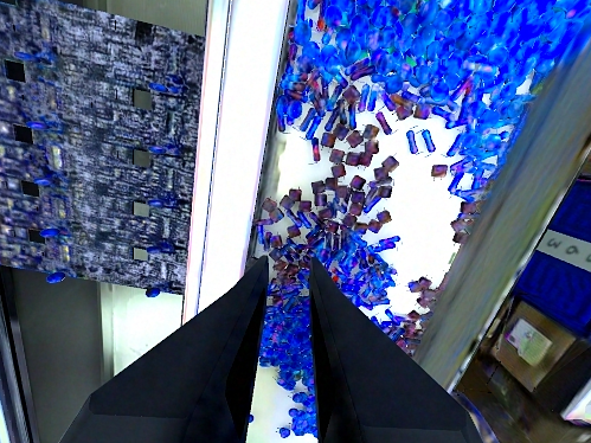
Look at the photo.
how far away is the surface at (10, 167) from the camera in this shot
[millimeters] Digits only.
180

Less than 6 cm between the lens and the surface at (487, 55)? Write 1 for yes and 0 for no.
0

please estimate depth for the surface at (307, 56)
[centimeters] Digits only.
14.9

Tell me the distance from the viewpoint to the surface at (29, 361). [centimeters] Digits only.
25.6

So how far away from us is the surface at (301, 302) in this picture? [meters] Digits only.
0.215

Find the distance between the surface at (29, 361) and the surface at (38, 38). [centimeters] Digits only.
32.6

